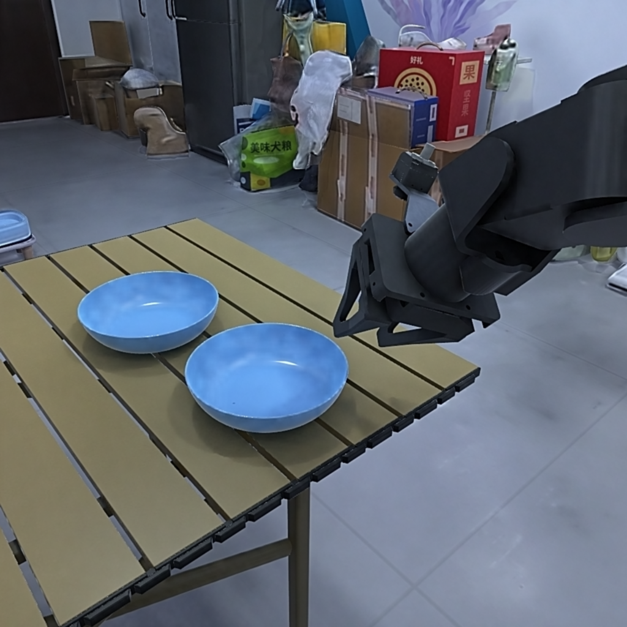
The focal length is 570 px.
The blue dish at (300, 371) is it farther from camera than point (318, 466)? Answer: Yes.
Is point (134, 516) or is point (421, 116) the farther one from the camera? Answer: point (421, 116)
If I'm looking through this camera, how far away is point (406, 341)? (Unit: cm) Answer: 43.9
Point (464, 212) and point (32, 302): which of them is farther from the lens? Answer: point (32, 302)
